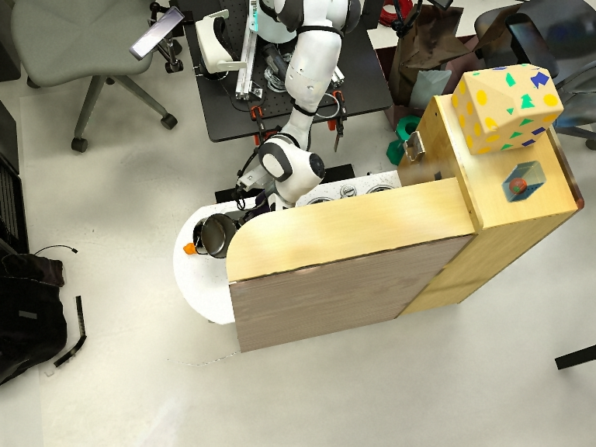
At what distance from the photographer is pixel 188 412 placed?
227.0 cm

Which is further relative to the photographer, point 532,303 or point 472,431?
point 532,303

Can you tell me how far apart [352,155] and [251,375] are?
40.64 inches

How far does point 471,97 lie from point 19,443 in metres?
1.923

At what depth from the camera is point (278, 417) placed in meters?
2.284

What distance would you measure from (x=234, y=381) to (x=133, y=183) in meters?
0.927

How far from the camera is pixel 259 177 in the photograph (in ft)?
5.594

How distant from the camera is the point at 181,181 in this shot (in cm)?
260.0

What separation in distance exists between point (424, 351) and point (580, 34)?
1383 millimetres

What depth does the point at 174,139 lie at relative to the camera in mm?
2670

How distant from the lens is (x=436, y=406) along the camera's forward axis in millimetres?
2333

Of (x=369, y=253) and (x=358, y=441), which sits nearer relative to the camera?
(x=369, y=253)

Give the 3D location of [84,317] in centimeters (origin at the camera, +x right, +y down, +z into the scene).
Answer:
(-82.5, 36.1, 237.2)

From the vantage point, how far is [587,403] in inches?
93.34

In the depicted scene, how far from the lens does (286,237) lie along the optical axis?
1.489 metres

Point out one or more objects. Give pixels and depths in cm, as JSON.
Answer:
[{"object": "large colorful cube", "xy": [506, 110], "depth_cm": 144.3}, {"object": "dark bag", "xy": [47, 272], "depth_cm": 227.9}, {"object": "silver pot", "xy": [214, 235], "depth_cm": 183.1}, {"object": "clear container", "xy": [535, 173], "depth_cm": 148.4}, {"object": "black cylinder", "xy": [270, 57], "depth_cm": 193.4}, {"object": "white vr headset", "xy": [223, 60], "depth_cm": 182.7}]

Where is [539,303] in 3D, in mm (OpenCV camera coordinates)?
(985, 324, 2505)

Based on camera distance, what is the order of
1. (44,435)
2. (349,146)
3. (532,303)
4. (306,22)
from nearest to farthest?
(306,22) < (44,435) < (532,303) < (349,146)
